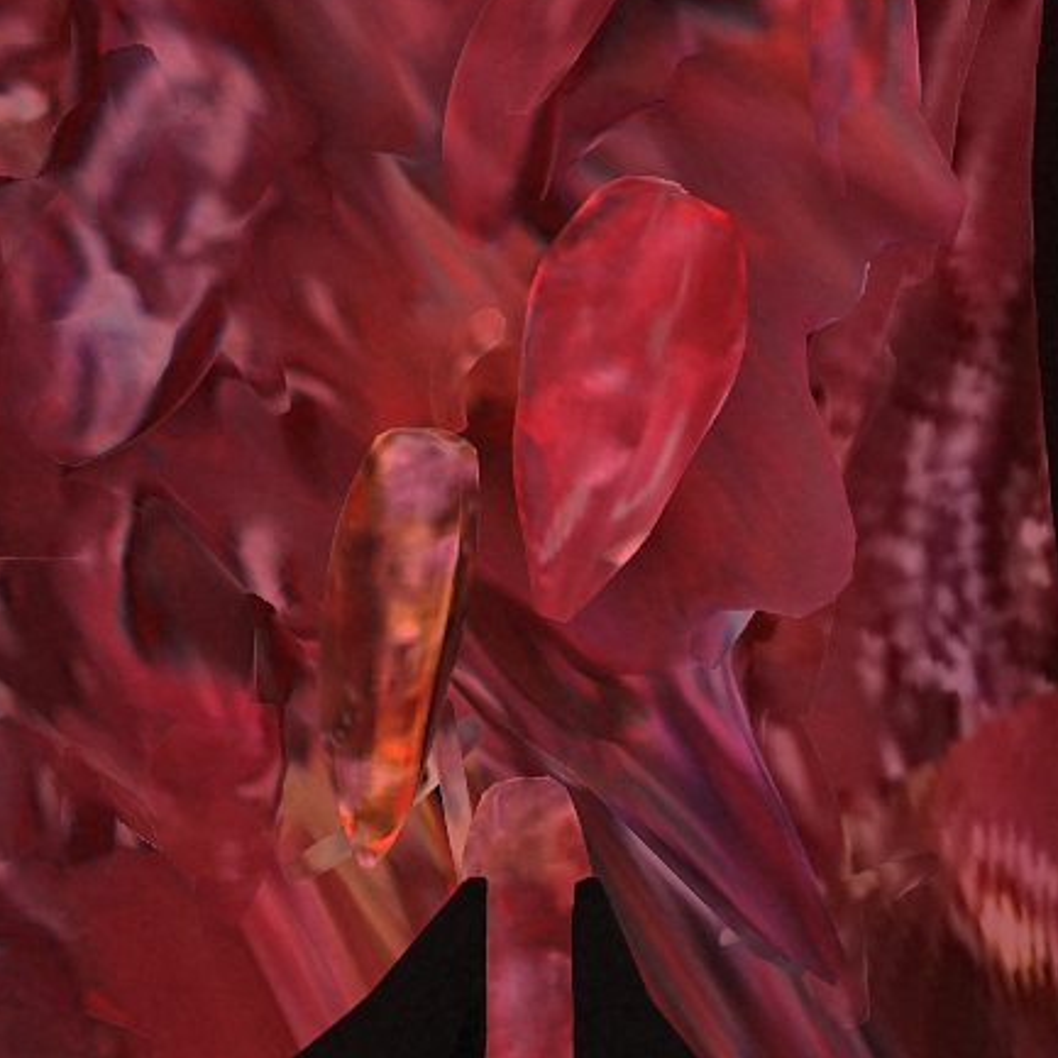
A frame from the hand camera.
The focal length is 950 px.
Tell me the distance between the camera and the mottled orange chili located at <387, 614>.
(A) 145 millimetres
(B) 82 millimetres
(C) 46 millimetres
A
I'd like to know the width of the mottled orange chili located at <387, 614>.
(A) 5 millimetres
(B) 11 millimetres
(C) 23 millimetres
(D) 49 millimetres
C
